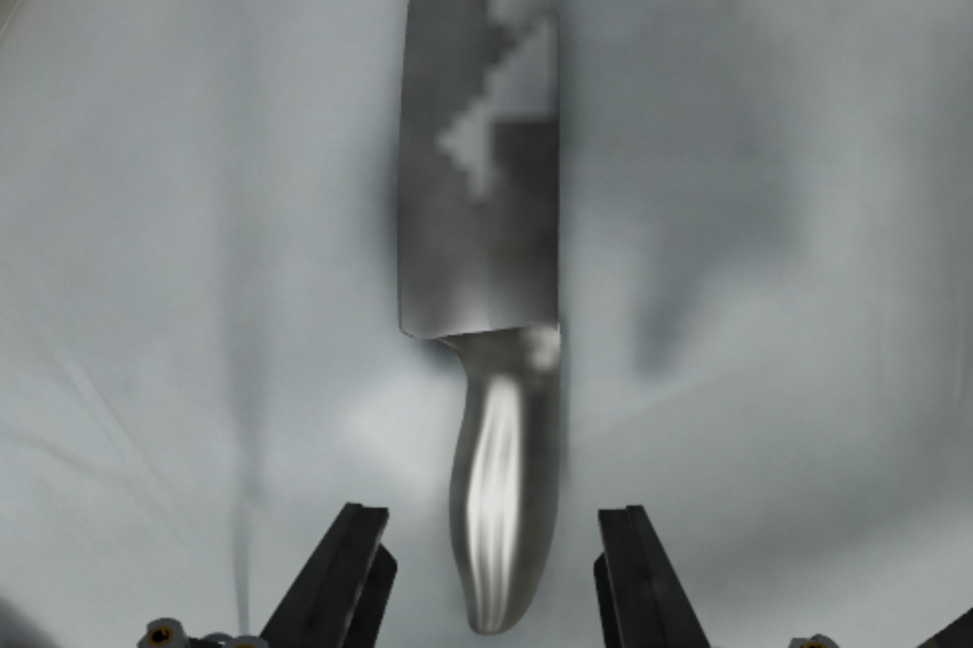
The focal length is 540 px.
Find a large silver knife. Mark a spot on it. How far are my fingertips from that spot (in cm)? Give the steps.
Where the fingertips would meet: at (494, 531), depth ≈ 14.8 cm
Large silver knife: at (464, 83), depth ≈ 13.9 cm
Ahead = object depth − fingertip depth = 13.9 − 14.8 = -0.9 cm
Right of the fingertips ≈ -0.9 cm
Down from the fingertips ≈ -12.7 cm
Distance = √(ahead² + right² + down²) = √((-0.9)² + (-0.9)² + (-12.7)²) = 12.8 cm
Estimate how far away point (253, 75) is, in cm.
14.0
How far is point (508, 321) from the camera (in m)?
0.167
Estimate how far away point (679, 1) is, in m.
0.133
